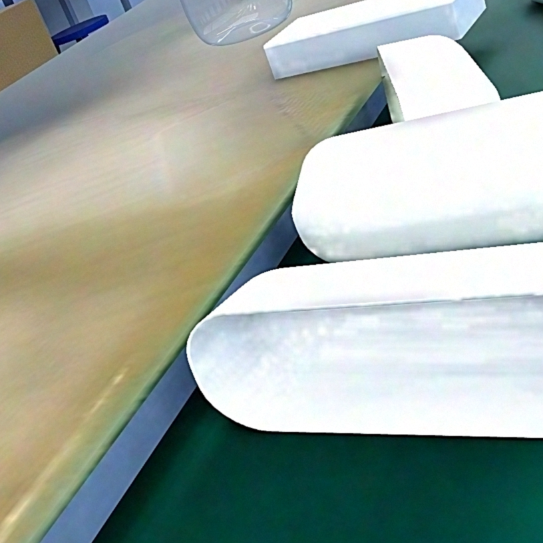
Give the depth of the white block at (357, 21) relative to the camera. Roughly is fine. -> 42 cm
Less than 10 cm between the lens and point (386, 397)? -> no
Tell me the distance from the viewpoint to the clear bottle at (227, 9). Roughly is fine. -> 55 cm
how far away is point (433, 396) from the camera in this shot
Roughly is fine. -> 20 cm
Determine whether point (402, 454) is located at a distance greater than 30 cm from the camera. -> no
